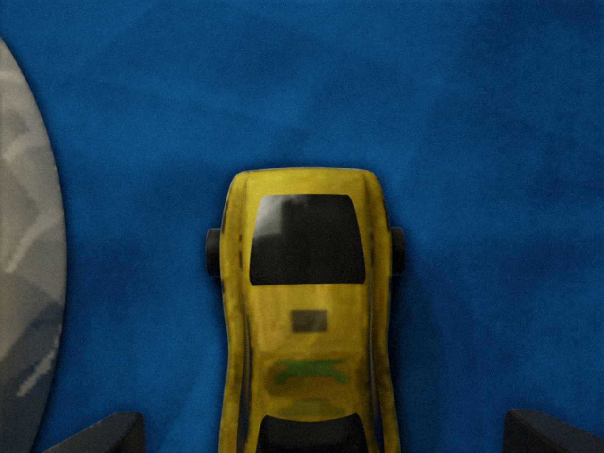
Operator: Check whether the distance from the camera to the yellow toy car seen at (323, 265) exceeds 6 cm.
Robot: yes
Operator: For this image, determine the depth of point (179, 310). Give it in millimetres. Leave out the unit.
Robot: 139
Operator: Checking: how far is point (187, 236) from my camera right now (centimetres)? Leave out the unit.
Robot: 14.2
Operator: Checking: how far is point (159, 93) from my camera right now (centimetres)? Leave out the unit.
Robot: 14.9
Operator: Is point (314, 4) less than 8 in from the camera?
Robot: yes
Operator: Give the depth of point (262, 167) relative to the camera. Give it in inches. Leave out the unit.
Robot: 5.8
